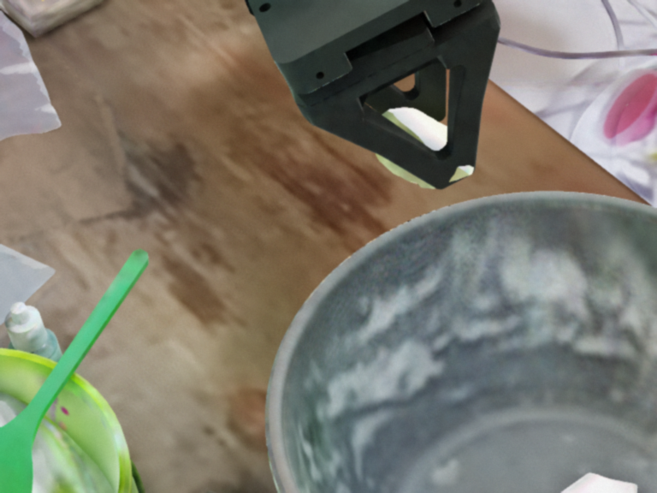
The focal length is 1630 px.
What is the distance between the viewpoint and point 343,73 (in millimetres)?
479

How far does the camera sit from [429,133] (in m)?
0.558

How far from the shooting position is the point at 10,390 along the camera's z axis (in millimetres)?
742

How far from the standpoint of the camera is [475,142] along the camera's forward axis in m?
0.548

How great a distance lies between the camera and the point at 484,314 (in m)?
0.671

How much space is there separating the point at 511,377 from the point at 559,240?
69mm

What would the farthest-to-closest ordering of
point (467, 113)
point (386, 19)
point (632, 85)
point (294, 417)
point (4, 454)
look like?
point (632, 85) > point (4, 454) > point (294, 417) > point (467, 113) > point (386, 19)

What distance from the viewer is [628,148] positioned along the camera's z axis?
183.1cm

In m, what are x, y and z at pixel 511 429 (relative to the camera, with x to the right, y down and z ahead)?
(0.076, 0.076, 0.678)

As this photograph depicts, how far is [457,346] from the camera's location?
67.4cm

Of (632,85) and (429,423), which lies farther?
(632,85)

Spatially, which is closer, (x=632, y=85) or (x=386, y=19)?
(x=386, y=19)

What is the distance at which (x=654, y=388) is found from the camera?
26.20 inches

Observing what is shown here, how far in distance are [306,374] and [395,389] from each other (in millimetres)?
63

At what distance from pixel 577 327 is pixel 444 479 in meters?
0.083

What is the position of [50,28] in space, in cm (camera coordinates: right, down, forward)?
(-16.8, -13.1, 98.2)

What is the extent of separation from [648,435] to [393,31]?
0.810 ft
